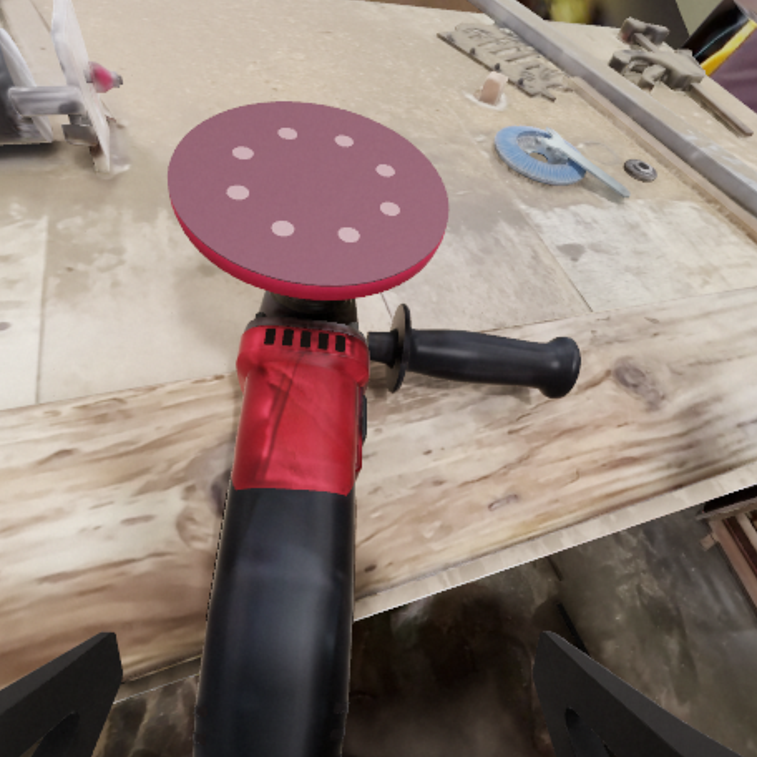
gripper-frame in-plane gripper move to point x=304, y=445 ... 1.5 centimetres left, 2.2 centimetres up.
Wrist camera up/down from the gripper's centerline toward point x=163, y=296 ... Up.
point x=163, y=296 approach-axis distance ahead of gripper ... 23.1 centimetres.
forward gap from the gripper tips along the gripper's pointing direction to point x=221, y=148 ... 11.8 centimetres.
point x=221, y=148 left/right from fingers ... 4.7 centimetres left.
forward distance from the jaw tips along the gripper's pointing direction to point x=304, y=445 ... 8.1 centimetres.
point x=163, y=296 lateral offset from the gripper axis ... 12.9 centimetres left.
